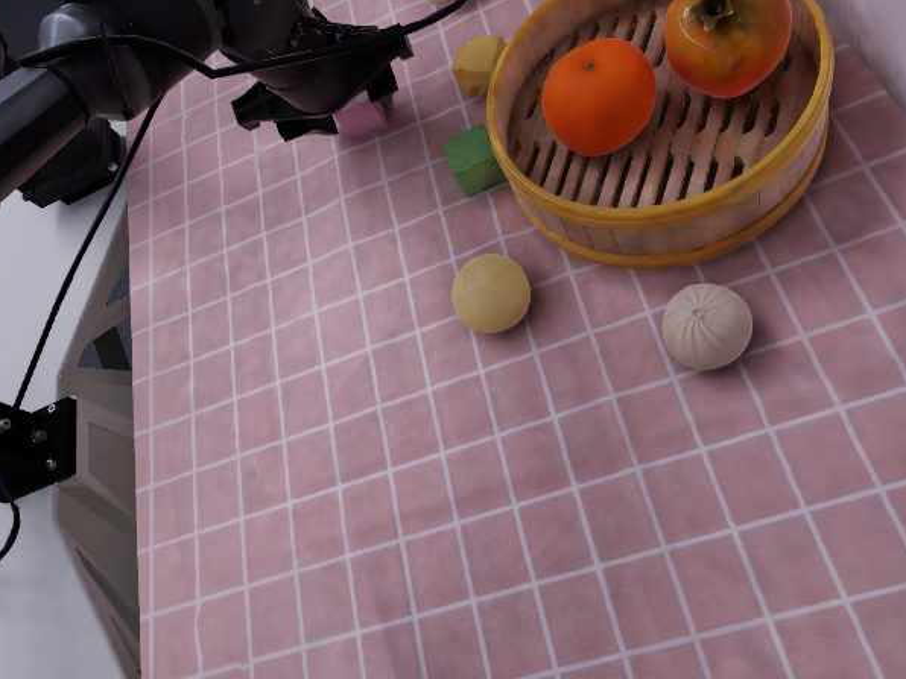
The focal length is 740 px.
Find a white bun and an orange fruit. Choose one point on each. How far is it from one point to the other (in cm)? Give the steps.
White bun: pixel (700, 313), depth ≈ 42.7 cm
Orange fruit: pixel (599, 105), depth ≈ 46.4 cm
Gap across the image ≈ 14.1 cm
Depth gap = 46.4 - 42.7 = 3.7 cm
Total distance = √(gap across the image² + depth gap²) = √(14.1² + 3.7²) = 14.6 cm
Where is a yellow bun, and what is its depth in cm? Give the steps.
Location: (487, 277)
Edges: (462, 321), (518, 266)
Apparent size = √((518 - 462)² + (321 - 266)²) = 78 px
Real size ≈ 5.3 cm
Distance from the camera = focal length · real size / apparent size = 740 · 5.3 / 78 = 50.3 cm
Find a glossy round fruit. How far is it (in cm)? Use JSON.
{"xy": [719, 32], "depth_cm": 43.8}
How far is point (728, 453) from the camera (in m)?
0.43
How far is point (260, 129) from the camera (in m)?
0.69
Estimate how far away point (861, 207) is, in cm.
45.8
